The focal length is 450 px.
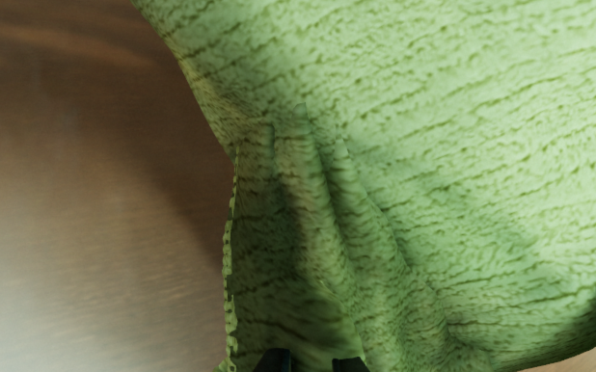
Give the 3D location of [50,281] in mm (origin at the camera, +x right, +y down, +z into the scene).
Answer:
(-108, 42, 194)

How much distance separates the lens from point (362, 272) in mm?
101

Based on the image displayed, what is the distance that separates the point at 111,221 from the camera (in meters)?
0.21

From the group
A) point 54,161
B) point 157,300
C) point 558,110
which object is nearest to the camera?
point 558,110

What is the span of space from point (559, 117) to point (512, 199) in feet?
0.06

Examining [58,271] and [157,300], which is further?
[157,300]

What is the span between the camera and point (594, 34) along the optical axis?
0.240ft

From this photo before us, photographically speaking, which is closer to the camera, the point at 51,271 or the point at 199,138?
the point at 51,271

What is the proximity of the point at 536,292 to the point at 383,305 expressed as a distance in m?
0.04

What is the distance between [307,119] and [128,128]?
0.14 metres

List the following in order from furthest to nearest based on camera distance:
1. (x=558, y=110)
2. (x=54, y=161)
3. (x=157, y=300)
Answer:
(x=157, y=300)
(x=54, y=161)
(x=558, y=110)

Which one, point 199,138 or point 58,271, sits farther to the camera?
point 199,138

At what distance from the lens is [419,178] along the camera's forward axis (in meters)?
0.09

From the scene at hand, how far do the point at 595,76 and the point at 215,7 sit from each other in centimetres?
7.2

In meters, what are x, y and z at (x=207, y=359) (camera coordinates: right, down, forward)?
(-0.049, 0.094, 0.240)

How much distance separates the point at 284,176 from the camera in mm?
100

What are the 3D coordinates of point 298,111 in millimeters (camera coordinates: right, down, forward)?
(0, -15, 92)

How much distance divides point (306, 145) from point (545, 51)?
0.05 m

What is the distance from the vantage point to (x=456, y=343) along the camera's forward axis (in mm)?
125

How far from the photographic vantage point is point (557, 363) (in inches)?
18.88

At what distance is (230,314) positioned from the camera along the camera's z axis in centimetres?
10.9

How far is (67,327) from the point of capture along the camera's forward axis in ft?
0.65

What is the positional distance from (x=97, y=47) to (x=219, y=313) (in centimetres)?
14.7
